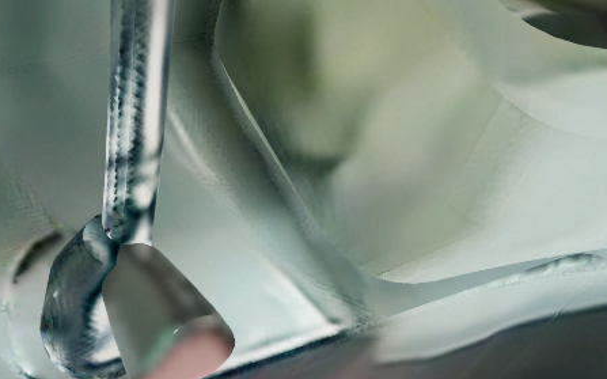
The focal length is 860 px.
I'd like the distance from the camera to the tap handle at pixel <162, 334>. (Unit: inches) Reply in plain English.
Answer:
Approximately 8.8 in.
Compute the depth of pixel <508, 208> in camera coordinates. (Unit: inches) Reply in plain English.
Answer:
The depth is 10.2 in.
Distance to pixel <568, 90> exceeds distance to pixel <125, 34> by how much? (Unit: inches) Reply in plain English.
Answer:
My estimate is 1.6 in.
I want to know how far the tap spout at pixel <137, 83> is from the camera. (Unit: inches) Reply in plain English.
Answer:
Roughly 8.4 in from the viewpoint.
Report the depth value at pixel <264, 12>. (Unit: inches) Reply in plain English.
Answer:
13.1 in.
